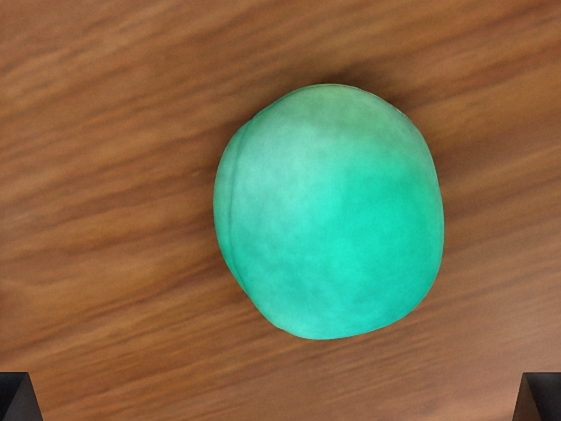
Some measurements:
Is the green ball's width under 84 mm? (Y/N)
Y
From this vantage point, how far off is the green ball? (in mm)
156 mm
